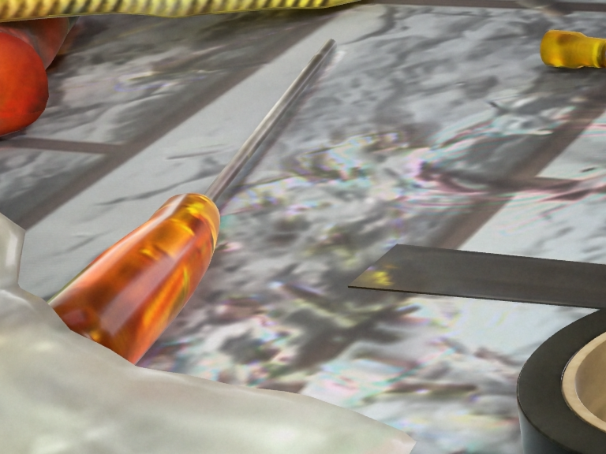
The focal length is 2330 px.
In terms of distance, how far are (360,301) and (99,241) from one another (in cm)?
6.7

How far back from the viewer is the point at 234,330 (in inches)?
16.24

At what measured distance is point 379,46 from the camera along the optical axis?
21.37 inches

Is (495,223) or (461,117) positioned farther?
(461,117)

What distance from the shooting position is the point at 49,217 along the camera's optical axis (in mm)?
475

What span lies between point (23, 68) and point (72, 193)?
1.63 inches

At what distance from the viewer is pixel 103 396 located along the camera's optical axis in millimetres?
353

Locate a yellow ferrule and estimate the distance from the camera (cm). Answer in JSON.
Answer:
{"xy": [600, 53], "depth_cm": 50.0}

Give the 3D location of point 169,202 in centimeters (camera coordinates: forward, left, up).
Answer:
(43.5, 2.5, 0.5)

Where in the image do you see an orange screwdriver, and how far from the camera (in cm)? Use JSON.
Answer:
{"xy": [125, 312], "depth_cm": 39.1}

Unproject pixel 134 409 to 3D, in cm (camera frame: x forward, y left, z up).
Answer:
(34.8, 2.5, -2.7)

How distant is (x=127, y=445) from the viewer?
342mm

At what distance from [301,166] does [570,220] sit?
6.8 centimetres

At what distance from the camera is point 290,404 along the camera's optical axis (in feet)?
1.115

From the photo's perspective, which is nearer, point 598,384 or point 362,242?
point 598,384

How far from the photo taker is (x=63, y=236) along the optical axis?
46.4cm

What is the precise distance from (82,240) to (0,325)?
0.089 metres

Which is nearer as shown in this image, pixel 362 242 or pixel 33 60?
pixel 362 242

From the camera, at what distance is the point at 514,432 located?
0.364 metres
